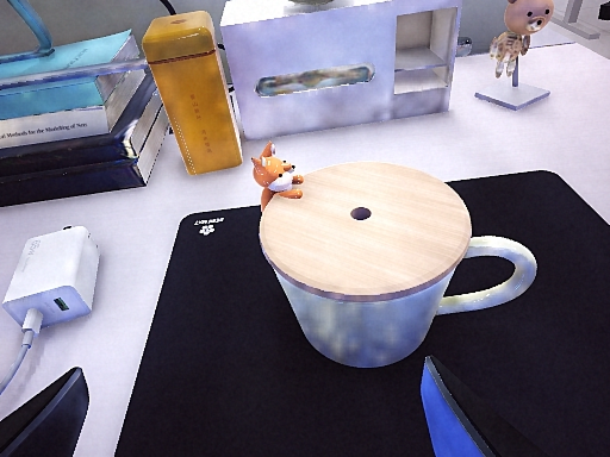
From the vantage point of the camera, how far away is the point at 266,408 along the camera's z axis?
0.206 meters

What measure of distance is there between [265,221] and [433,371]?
0.396ft

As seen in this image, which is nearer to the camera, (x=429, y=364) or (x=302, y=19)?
(x=429, y=364)

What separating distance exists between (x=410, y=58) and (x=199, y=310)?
34.8cm

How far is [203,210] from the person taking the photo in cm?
35.2

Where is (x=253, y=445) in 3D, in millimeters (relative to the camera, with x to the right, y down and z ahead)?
(-25, 106, 193)

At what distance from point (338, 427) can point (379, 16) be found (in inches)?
13.86

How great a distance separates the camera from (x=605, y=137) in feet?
1.209

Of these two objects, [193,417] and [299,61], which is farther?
[299,61]

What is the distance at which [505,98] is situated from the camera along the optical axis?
439 mm

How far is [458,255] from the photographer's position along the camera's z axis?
0.169 metres

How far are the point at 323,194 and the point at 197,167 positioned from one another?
0.219 meters

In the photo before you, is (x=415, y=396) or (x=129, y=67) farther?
(x=129, y=67)

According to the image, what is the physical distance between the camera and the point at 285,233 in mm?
191

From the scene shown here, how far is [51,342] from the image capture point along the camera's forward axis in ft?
0.848

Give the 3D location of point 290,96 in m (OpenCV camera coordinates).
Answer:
(-0.016, -0.138, 0.415)

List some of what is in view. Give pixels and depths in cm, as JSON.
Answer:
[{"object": "turquoise book", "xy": [31, 100], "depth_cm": 37.5}, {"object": "wooden mug lid", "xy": [390, 243], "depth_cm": 17.8}, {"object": "dark book", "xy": [82, 175], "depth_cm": 38.1}, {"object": "yellow box-shaped container", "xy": [191, 110], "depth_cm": 35.6}, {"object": "white charger", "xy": [72, 260], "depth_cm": 27.1}]

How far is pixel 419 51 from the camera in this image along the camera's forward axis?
17.56 inches
